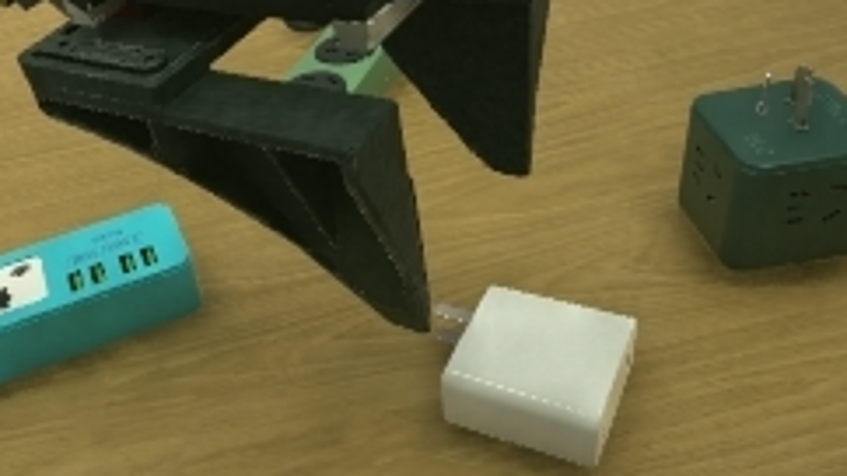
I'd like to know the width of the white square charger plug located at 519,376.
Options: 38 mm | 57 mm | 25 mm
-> 57 mm
